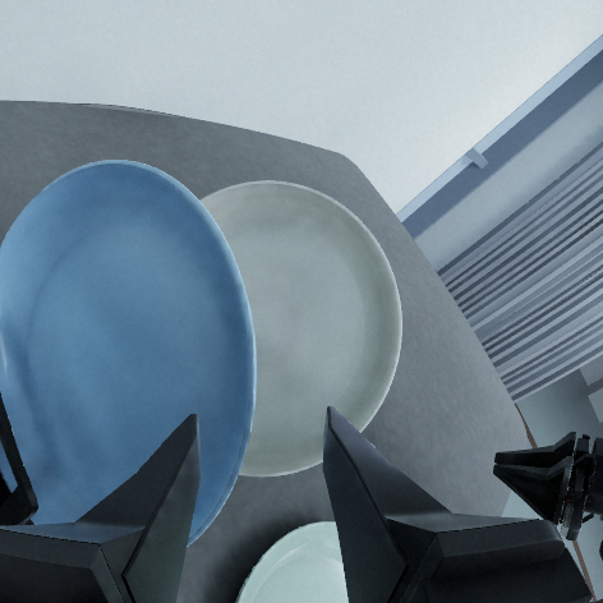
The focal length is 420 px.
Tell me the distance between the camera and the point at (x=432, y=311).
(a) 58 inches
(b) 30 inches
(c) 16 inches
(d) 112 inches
(b) 30 inches

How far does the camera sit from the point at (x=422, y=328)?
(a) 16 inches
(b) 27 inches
(b) 27 inches

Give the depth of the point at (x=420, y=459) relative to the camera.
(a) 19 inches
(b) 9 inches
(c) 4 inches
(a) 19 inches

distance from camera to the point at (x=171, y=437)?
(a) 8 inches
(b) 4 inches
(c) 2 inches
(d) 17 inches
(b) 4 inches

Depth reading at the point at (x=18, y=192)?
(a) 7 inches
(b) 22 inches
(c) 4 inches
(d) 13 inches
(d) 13 inches

